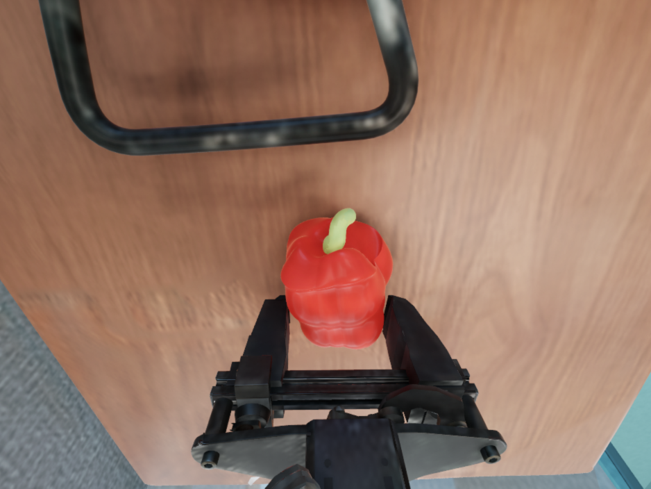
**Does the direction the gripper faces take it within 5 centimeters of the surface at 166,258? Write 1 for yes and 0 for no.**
0

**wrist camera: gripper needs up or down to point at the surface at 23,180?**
up

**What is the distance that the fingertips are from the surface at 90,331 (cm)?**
15.7

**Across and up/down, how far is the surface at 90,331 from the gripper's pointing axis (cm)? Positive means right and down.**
[-15.3, 3.3]

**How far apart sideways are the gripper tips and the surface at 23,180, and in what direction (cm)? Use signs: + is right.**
-15.0

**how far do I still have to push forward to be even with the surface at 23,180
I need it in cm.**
1.6

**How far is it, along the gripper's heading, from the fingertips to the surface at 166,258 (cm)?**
1.6

